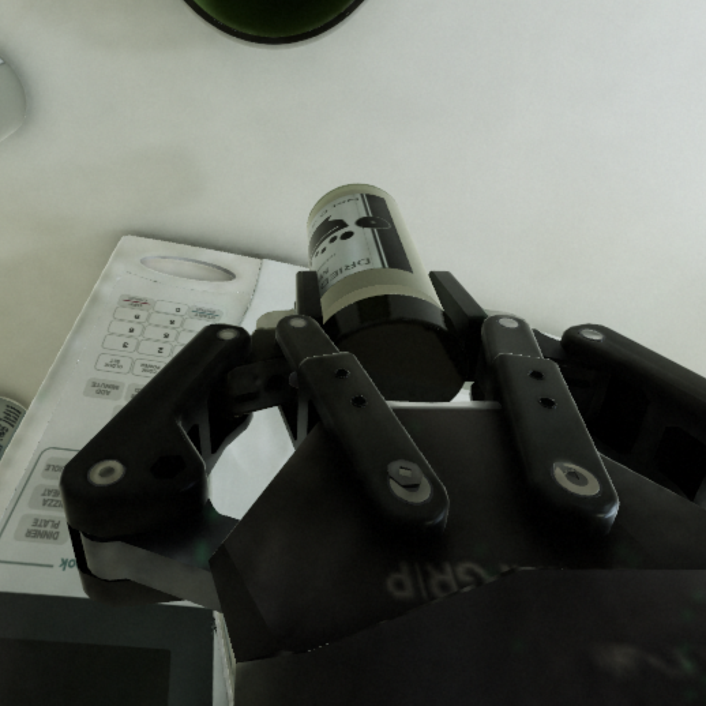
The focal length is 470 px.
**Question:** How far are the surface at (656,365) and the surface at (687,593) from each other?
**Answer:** 8.6 centimeters

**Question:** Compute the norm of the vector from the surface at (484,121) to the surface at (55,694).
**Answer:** It comes to 33.8 centimeters.

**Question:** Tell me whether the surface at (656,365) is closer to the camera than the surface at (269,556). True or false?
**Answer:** False.

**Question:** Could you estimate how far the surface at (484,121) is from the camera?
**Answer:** Approximately 30.1 centimeters.

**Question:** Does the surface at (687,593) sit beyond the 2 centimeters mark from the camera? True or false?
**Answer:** True.

